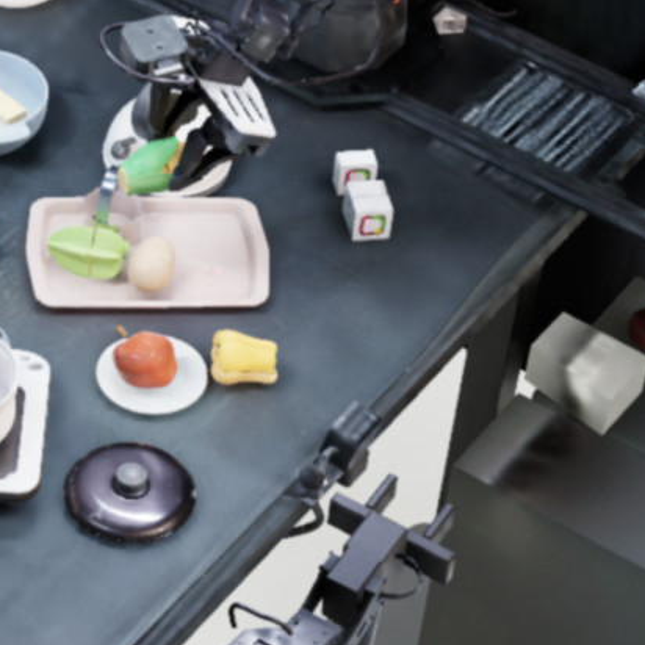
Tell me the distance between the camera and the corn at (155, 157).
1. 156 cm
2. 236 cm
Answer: 2.
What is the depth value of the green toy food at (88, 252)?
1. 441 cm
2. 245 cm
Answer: 2.
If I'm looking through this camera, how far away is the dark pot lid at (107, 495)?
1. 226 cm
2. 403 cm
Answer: 1.
